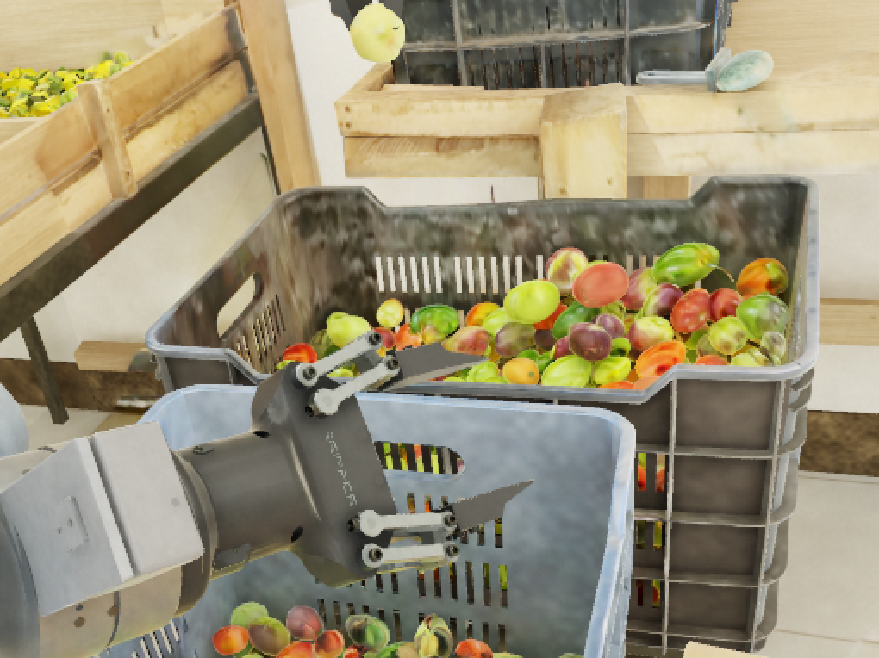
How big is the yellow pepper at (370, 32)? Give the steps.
Real size ~ 2.9 cm
Edges: (350, 32), (405, 32)
Size in the image = 405 - 350 = 55 px
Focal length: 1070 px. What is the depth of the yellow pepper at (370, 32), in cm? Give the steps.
Depth = focal length * real size / size in the image = 1070 * 2.9 / 55 = 56.4 cm
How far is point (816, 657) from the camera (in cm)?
169.8
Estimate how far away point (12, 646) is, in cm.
36.7
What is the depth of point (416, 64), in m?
1.290
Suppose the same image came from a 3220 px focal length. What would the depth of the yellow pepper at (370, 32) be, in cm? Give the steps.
Depth = focal length * real size / size in the image = 3220 * 2.9 / 55 = 169.8 cm
